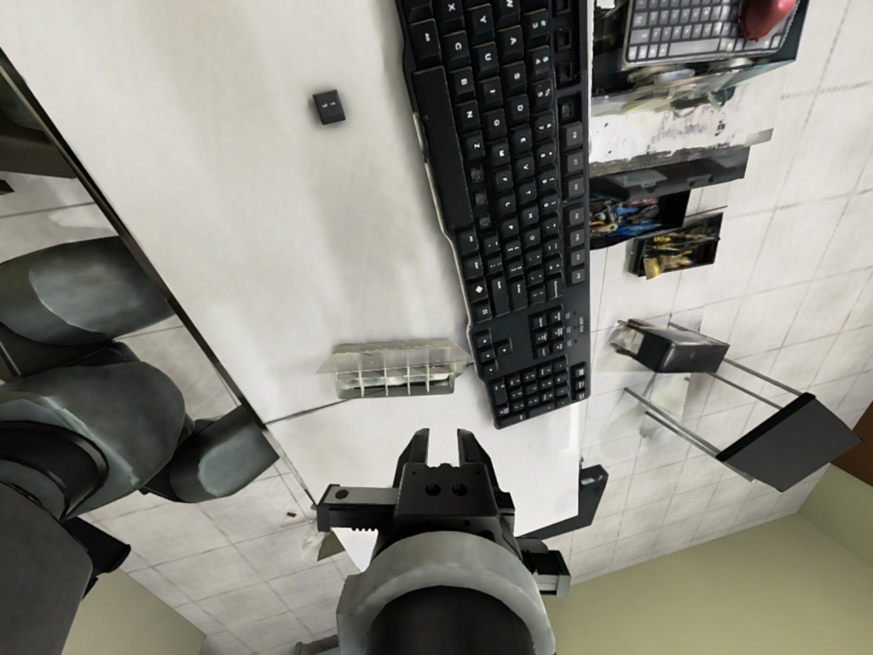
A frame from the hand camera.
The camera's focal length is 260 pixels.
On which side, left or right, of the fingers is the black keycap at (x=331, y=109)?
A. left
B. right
A
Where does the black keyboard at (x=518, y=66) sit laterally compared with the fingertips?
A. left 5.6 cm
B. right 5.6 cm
B
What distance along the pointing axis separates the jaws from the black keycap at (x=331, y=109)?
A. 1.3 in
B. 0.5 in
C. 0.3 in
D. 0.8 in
A
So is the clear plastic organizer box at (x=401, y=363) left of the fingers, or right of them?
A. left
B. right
A
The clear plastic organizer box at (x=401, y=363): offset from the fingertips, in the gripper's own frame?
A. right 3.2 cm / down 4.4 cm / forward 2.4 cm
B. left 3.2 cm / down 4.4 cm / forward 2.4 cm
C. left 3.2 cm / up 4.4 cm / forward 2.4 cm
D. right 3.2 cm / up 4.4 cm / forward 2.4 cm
C
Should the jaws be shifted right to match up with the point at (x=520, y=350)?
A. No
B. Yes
B
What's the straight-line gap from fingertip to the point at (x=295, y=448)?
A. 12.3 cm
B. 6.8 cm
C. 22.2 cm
C
